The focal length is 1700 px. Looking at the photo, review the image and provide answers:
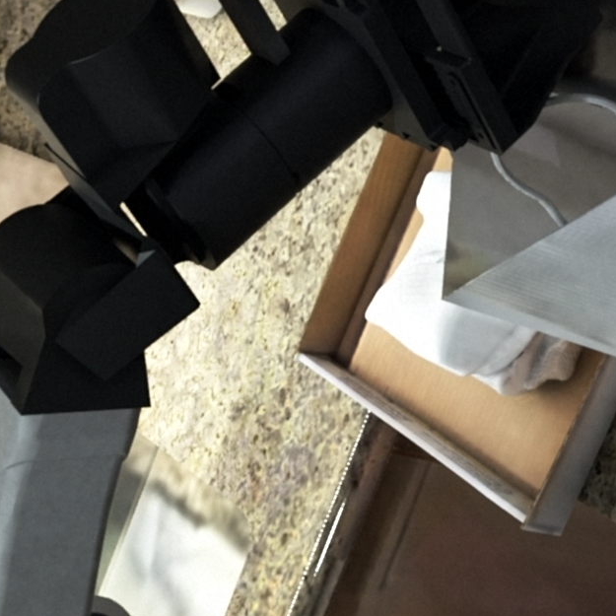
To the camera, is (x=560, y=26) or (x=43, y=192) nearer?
(x=560, y=26)

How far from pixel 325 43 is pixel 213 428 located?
92.9 centimetres

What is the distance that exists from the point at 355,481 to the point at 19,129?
63.5 centimetres

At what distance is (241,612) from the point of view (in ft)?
4.903

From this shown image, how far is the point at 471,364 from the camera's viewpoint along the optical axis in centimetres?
125.2

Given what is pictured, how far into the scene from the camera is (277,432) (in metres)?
1.514

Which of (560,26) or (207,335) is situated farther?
(207,335)

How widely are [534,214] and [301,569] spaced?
1.953 feet

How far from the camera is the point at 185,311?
0.677 m

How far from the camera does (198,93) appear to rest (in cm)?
65.4

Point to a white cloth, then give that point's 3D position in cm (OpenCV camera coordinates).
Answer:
(502,383), at (14.3, 5.6, 125.1)

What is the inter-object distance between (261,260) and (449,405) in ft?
1.029

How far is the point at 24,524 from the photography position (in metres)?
0.698

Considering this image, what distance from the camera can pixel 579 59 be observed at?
2.471 feet

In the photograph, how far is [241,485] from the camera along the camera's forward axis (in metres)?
1.536

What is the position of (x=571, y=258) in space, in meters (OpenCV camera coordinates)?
(0.133, -0.025, 0.857)

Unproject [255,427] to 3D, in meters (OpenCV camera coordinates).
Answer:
(-0.047, 0.108, 1.540)

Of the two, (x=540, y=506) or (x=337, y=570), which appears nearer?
(x=540, y=506)
